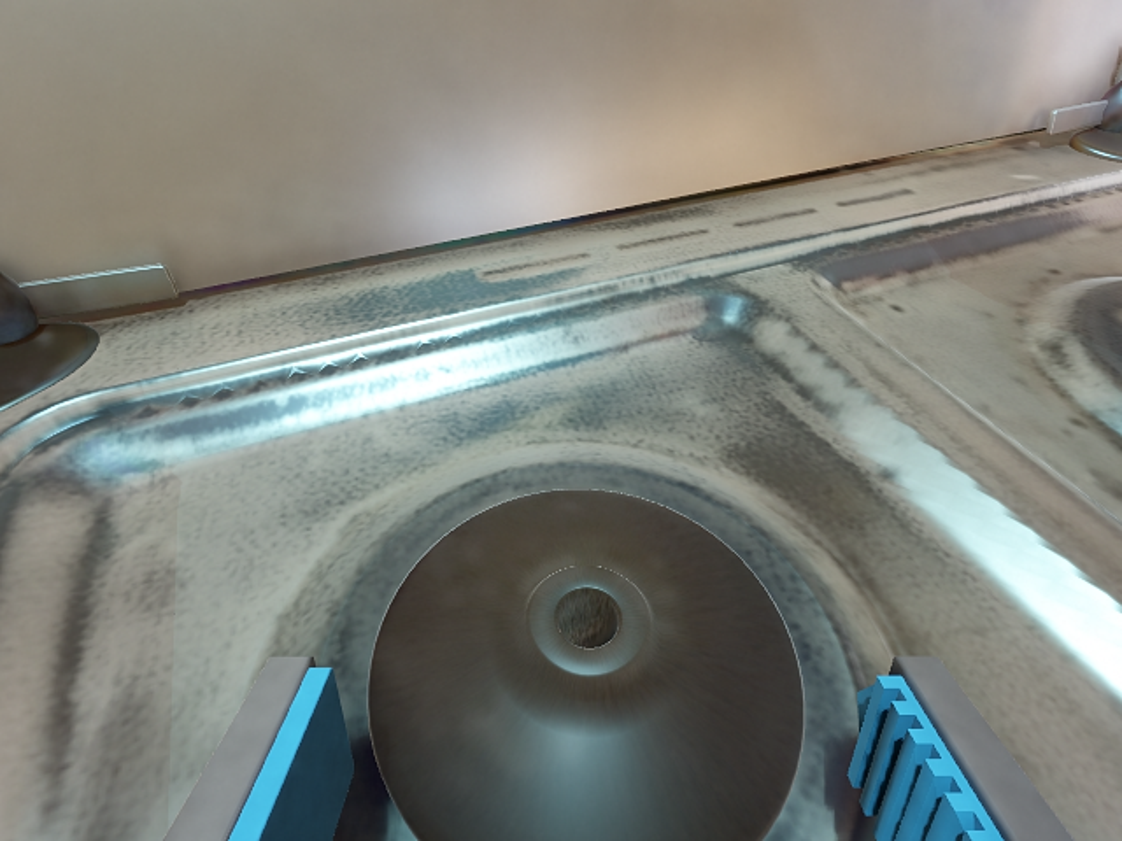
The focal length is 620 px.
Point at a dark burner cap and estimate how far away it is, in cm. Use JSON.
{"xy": [675, 712], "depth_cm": 10.1}
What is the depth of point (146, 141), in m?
0.176
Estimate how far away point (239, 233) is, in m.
0.194
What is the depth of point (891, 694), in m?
0.081
